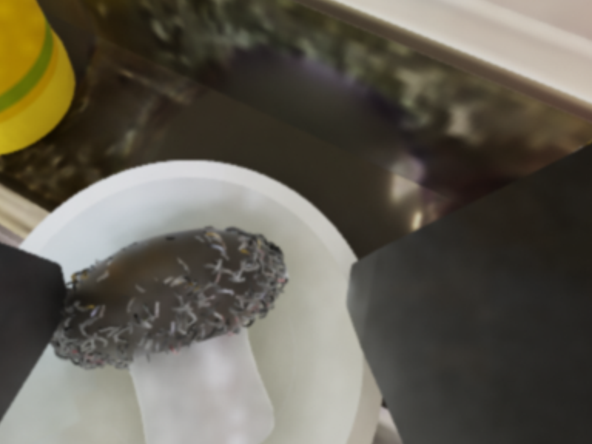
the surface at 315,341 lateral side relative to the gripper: right
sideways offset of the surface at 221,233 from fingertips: right by 3 millimetres
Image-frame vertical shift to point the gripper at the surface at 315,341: down
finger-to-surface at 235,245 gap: 11 millimetres
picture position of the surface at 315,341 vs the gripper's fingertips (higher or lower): lower
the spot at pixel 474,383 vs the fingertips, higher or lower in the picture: lower
